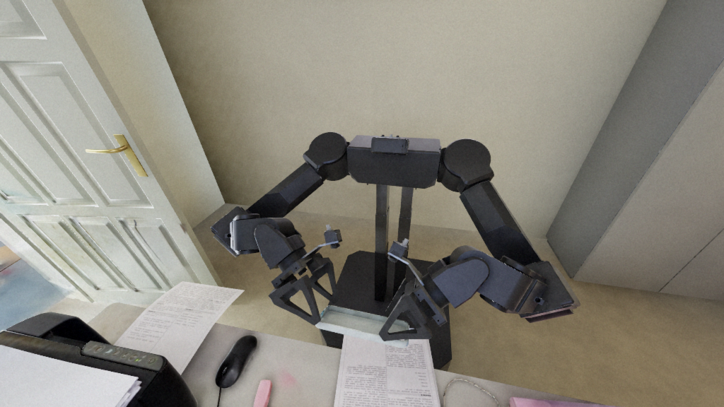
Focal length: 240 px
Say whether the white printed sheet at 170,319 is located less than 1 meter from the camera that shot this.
yes

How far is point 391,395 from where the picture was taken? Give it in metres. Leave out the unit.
0.496

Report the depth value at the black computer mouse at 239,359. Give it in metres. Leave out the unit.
0.546

